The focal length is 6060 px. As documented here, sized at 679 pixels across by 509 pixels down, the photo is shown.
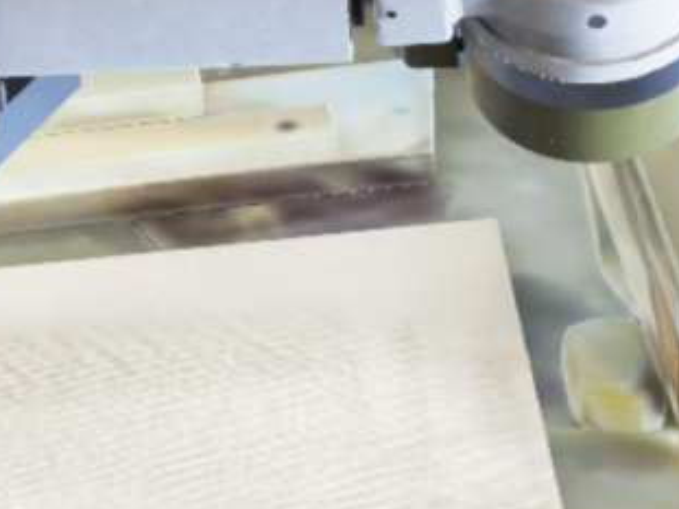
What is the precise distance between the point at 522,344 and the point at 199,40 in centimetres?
67.9

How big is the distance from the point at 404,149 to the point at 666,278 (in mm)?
206

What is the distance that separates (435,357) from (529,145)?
1.962 ft

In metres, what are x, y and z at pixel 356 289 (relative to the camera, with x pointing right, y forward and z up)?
(0.007, 2.598, -0.015)

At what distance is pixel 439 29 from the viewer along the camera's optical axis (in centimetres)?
191.0

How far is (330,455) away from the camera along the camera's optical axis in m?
2.509

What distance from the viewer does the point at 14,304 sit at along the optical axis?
8.527ft

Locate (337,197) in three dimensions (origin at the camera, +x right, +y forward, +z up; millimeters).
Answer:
(-1, 2676, 25)

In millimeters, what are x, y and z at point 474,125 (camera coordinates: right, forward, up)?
(61, 2720, 58)

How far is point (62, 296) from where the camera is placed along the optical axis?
8.538 feet

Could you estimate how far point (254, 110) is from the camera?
2705 millimetres

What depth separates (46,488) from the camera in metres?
2.499

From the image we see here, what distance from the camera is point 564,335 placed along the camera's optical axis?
2595mm

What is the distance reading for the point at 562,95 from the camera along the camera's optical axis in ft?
6.346

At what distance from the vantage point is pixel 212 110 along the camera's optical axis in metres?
2.706
